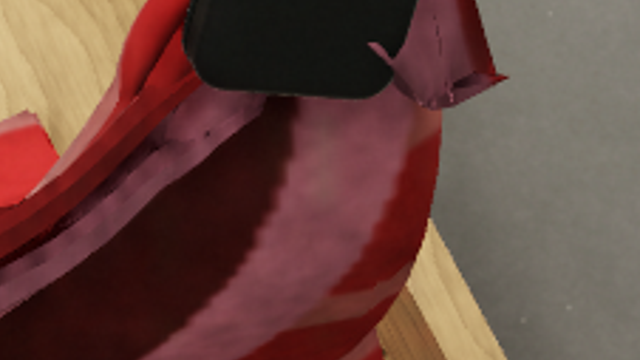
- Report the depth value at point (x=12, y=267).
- 378 millimetres
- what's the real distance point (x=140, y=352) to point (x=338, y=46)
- 60 millimetres
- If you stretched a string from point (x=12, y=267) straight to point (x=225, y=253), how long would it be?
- 34 millimetres
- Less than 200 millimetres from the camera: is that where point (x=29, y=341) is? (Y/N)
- N
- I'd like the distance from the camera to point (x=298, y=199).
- 402 millimetres
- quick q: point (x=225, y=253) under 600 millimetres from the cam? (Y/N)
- Y
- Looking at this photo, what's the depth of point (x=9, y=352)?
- 400 millimetres
